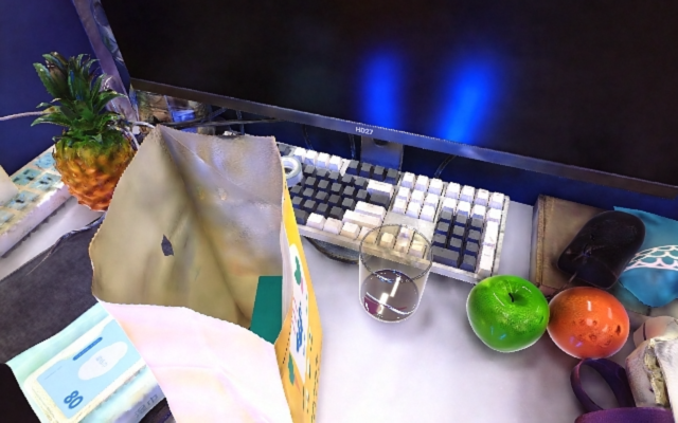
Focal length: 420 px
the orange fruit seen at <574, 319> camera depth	415 mm.
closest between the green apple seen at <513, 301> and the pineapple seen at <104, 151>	The green apple.
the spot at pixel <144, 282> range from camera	256 mm.
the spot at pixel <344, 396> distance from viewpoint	428 mm.
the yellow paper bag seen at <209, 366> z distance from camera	233 mm.
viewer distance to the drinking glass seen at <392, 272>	525 mm.
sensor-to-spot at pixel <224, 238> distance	366 mm.
